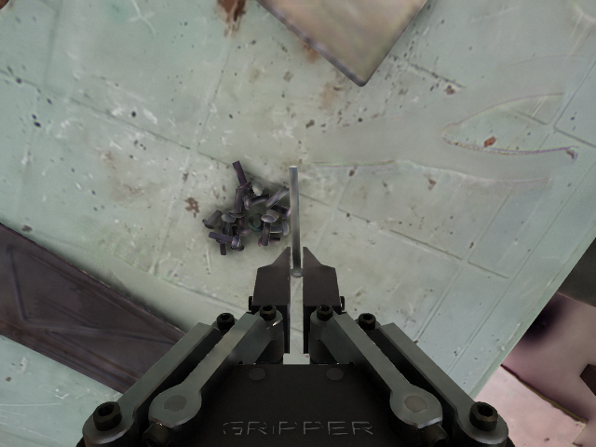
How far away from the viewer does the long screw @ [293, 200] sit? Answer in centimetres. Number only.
17.2

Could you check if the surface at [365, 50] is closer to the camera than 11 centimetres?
No.

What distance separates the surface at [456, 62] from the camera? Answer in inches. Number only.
9.3

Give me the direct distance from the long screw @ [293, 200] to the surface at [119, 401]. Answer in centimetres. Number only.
10.2

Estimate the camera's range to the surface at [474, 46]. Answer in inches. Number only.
9.2

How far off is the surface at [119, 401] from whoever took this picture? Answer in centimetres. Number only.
9.1

